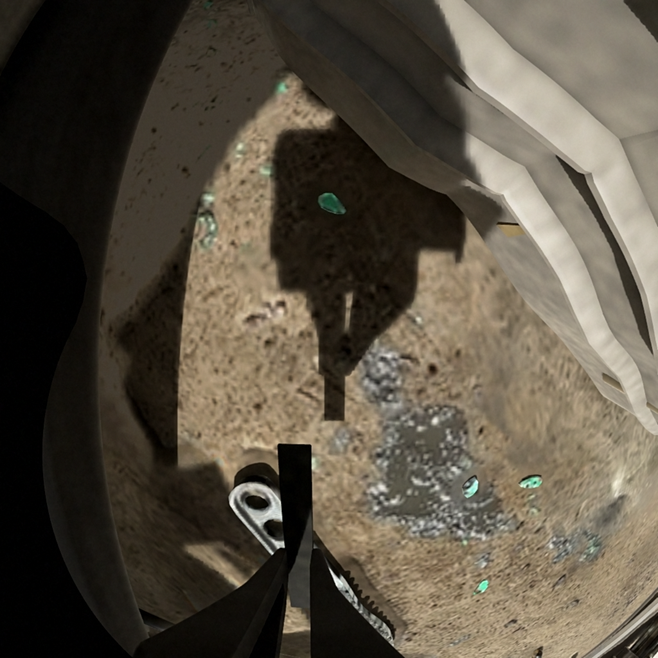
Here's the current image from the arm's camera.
<question>Estimate how far from the lens the spot at pixel (264, 643) is.
A. 1.6 cm
B. 7.0 cm
C. 3.4 cm</question>
<answer>B</answer>
<question>Judging from the image, how far is the flat metal bar at (247, 512) from the spot at pixel (18, 282)?
A. 19.1 cm
B. 42.0 cm</question>
<answer>A</answer>
<question>Does the flat metal bar at (247, 512) fall at a range of less than 9 cm from the camera?
A. Yes
B. No</question>
<answer>B</answer>
<question>Which of the spot at pixel (18, 282) and the spot at pixel (656, 405) is at the front, depth-wise?
A. the spot at pixel (18, 282)
B. the spot at pixel (656, 405)</question>
<answer>A</answer>
<question>i need the depth for the spot at pixel (520, 76)
A. 3.6 cm
B. 7.6 cm</question>
<answer>A</answer>
<question>Which is closer to where the photo was taken from, the spot at pixel (159, 64) or the spot at pixel (545, 114)?
A. the spot at pixel (159, 64)
B. the spot at pixel (545, 114)</question>
<answer>B</answer>
<question>What depth does the camera see the spot at pixel (78, 353) at?
A. 9.0 cm
B. 4.3 cm</question>
<answer>A</answer>
<question>Could you tell me how far apart the spot at pixel (520, 76) and the spot at pixel (545, 114) really are in cm?</question>
<answer>0.8 cm</answer>
